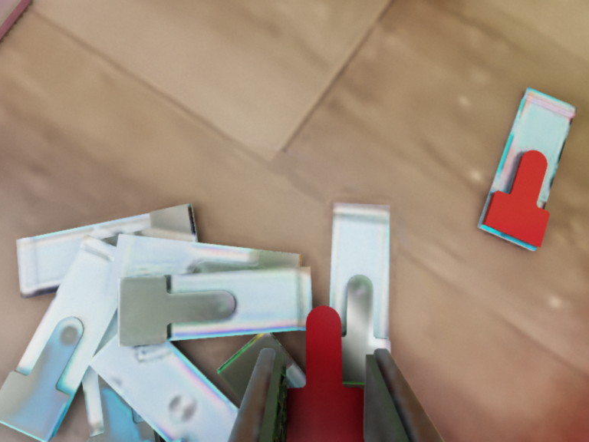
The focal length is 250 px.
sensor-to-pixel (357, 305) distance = 0.092 m
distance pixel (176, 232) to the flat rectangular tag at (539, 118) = 0.152 m
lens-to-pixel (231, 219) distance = 0.100 m
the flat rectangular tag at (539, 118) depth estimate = 0.101 m
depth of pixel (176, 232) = 0.096 m
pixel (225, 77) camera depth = 0.108 m
